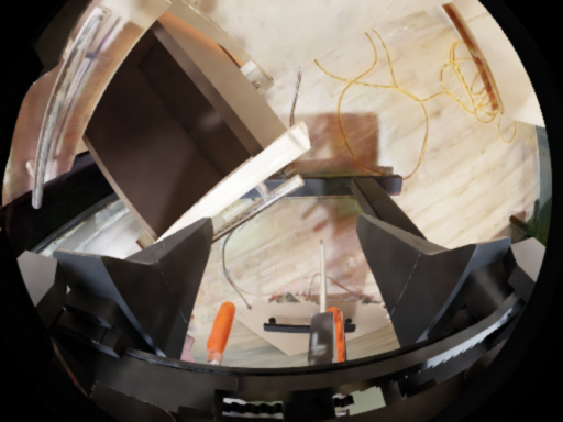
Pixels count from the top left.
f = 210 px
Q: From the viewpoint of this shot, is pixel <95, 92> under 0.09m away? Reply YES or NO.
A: NO
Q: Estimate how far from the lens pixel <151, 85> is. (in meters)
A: 0.353m
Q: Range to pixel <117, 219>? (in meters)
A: 0.239m
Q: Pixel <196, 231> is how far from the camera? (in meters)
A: 0.087m
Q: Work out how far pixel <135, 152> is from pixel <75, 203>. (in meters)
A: 0.119m
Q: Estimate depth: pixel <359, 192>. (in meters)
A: 0.647m
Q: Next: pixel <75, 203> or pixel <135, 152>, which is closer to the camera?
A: Pixel <75, 203>
